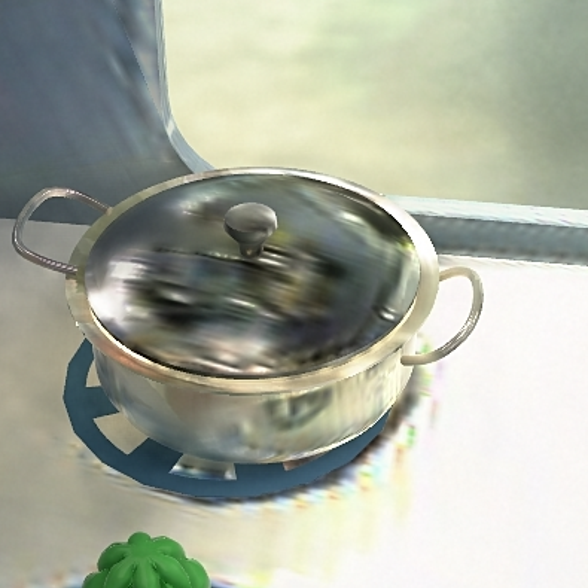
distance camera the point at (124, 554)
[a] 53.1 centimeters [b] 33.5 centimeters
-> b
Estimate depth: the silver pot lid near (271, 249).
[a] 14.2 centimeters [b] 84.7 centimeters [c] 25.8 centimeters [d] 46.7 centimeters
-> d
Depth of the point at (325, 471) from the viewer?
[a] 22.7 centimeters [b] 92.0 centimeters [c] 45.7 centimeters [d] 185.0 centimeters
-> c
What is the distance between the camera and the point at (247, 299)?
[a] 11.4 centimeters [b] 18.0 centimeters [c] 28.5 centimeters [d] 45.1 centimeters
-> d
What's the length of the vector from the silver pot lid near (271, 249) to the point at (338, 265)?
-> 1.9 centimeters.
I want to know how far the point at (338, 265) is from the camera.
[a] 23.3 centimeters [b] 46.2 centimeters
-> b
